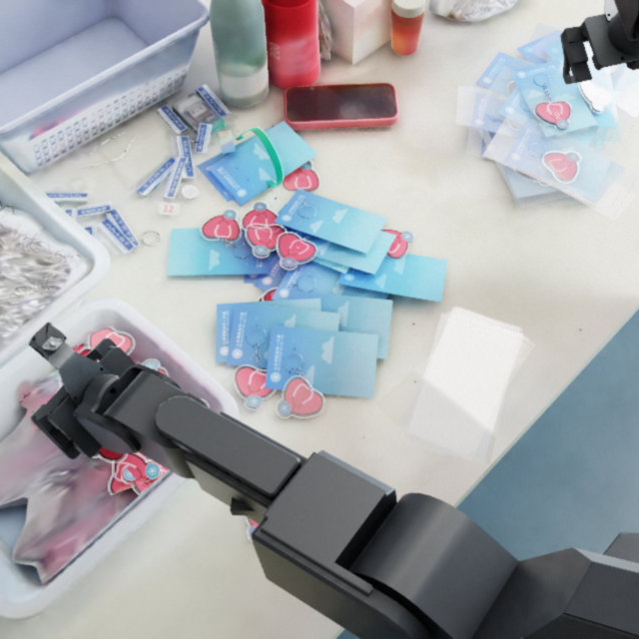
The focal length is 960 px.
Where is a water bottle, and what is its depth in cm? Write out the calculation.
Position in the image: (251, 69)
Edge pixels: (213, 54), (266, 50)
Size in pixels = sqrt((266 - 213)^2 + (54 - 50)^2) = 53 px
Physical size ≈ 7.4 cm
Distance = focal length * physical size / size in pixels = 960 * 7.4 / 53 = 134.0 cm
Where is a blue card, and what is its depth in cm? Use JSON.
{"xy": [375, 316], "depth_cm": 120.4}
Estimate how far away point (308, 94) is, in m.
1.411
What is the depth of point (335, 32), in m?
1.440
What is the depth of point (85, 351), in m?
1.101
